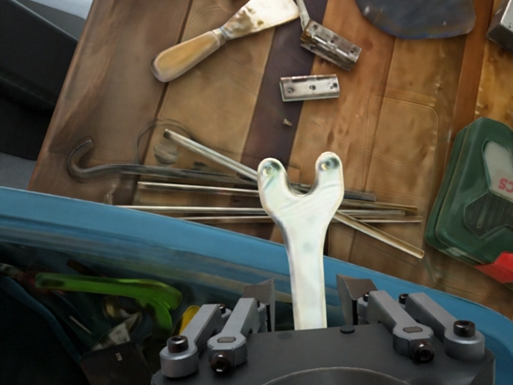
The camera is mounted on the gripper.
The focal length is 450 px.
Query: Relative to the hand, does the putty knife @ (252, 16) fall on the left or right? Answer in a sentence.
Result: Relative to the gripper, the putty knife @ (252, 16) is on the left.
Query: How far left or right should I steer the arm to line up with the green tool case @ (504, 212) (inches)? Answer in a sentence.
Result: To line the gripper up with the green tool case @ (504, 212), it needs to move 8.7 in to the right.
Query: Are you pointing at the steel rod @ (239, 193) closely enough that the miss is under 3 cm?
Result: no
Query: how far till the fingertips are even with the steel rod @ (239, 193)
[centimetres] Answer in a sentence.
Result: Along the gripper's pointing direction, the steel rod @ (239, 193) lies ahead of the fingertips by 21.5 cm.
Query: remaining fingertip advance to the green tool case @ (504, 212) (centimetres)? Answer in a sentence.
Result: Measured along the approach axis, the fingertips are short of the green tool case @ (504, 212) by 24.3 cm.
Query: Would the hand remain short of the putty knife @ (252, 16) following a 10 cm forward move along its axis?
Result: yes
